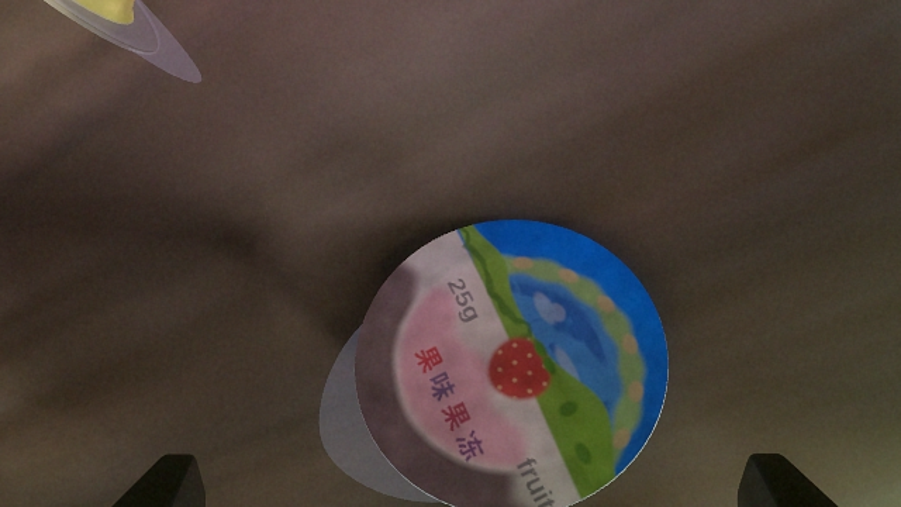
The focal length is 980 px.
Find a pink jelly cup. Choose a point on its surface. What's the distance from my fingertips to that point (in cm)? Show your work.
Where the fingertips would meet: pixel (471, 467), depth ≈ 12.9 cm
Pink jelly cup: pixel (515, 317), depth ≈ 15.7 cm
Ahead = object depth − fingertip depth = 15.7 − 12.9 = 2.8 cm
Right of the fingertips ≈ 0.8 cm
Down from the fingertips ≈ -1.8 cm
Distance = √(ahead² + right² + down²) = √(2.8² + 0.8² + (-1.8)²) = 3.4 cm
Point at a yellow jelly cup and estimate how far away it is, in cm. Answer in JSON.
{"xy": [138, 31], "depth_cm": 11.9}
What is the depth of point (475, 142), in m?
0.157
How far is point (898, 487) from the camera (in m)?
0.205
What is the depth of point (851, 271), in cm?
16.8
